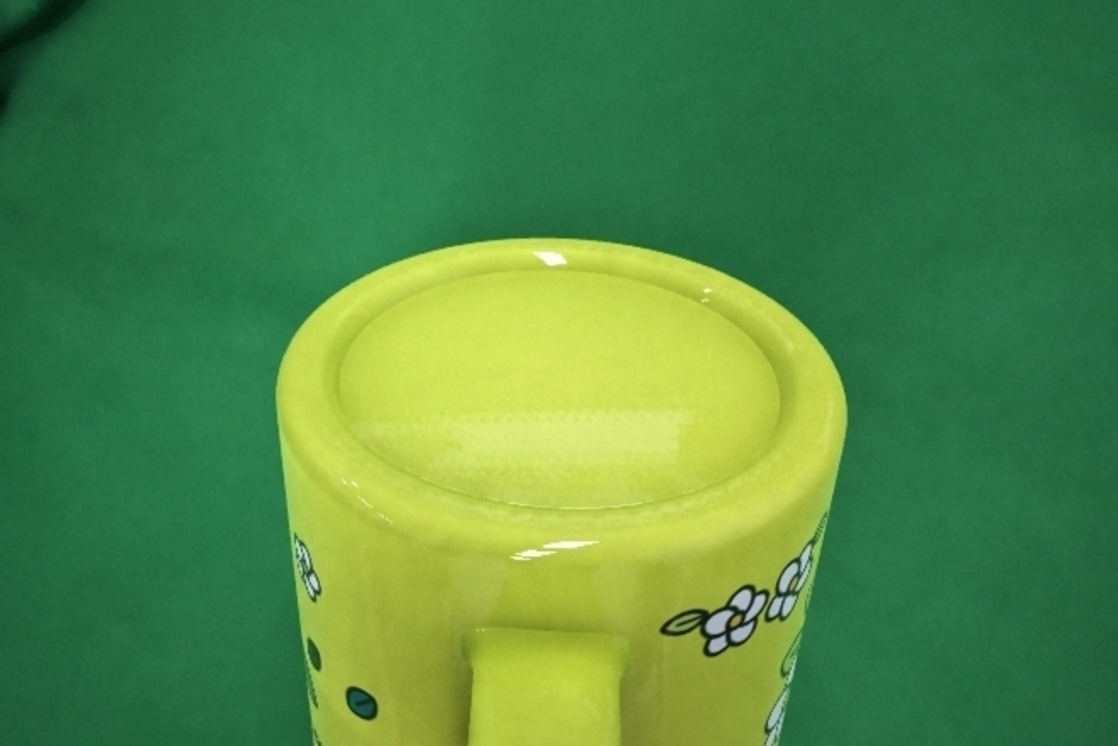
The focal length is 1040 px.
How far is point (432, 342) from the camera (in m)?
0.164
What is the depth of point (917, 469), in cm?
24.3
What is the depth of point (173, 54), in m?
0.279
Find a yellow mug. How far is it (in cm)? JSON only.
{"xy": [636, 562], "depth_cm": 12.2}
